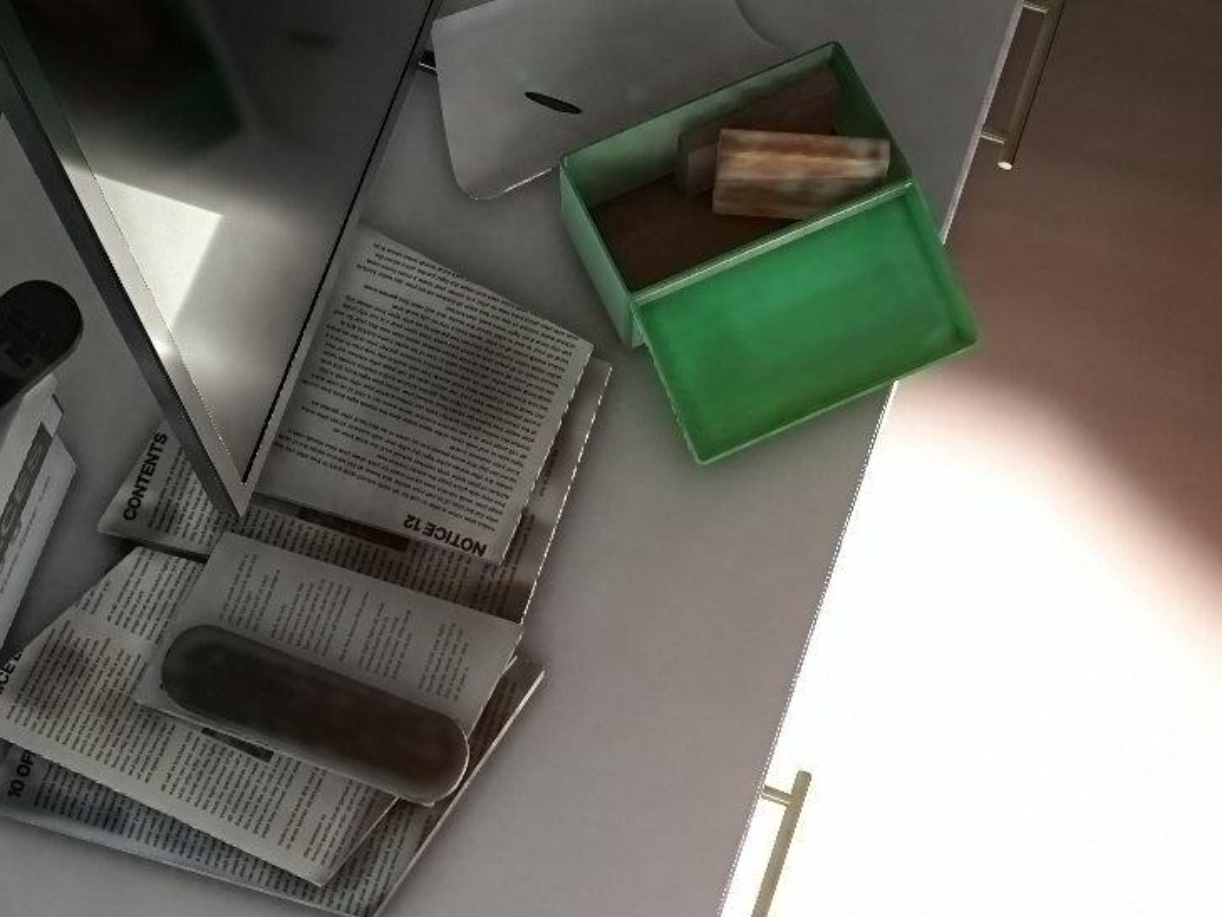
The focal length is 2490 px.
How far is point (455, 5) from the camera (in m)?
1.22
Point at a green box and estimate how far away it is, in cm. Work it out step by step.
Pixel: (751, 341)
Endpoints: (695, 99), (830, 408)
Size in pixels = √((830 - 695)² + (408 - 99)²) = 337 px
True size ≈ 15.4 cm
Depth = focal length × true size / size in pixels = 2490 × 15.4 / 337 = 113.8 cm
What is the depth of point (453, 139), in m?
1.18
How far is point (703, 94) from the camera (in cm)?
112.8
